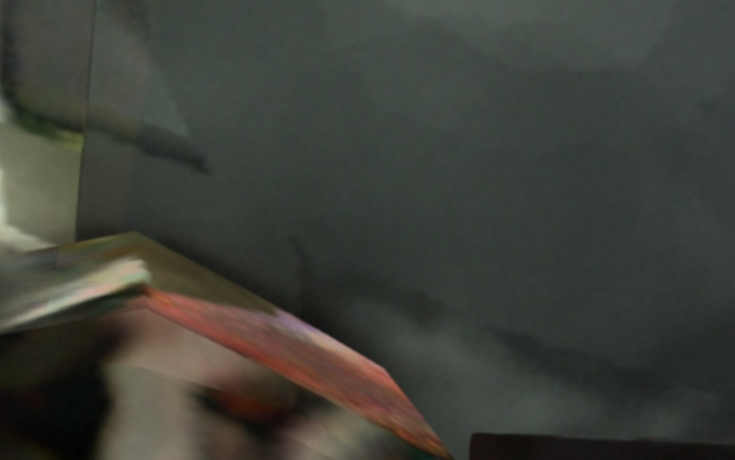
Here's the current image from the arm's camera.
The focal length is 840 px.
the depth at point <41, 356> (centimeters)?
It's about 8.7 centimeters away.
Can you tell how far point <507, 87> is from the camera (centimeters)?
Roughly 12.4 centimeters.
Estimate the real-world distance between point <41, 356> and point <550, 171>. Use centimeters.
Around 7.9 centimeters, point to point.
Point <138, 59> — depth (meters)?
Roughly 0.118 meters from the viewpoint.
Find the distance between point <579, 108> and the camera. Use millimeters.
I'd say 126 millimeters.
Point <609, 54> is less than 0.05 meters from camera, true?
no
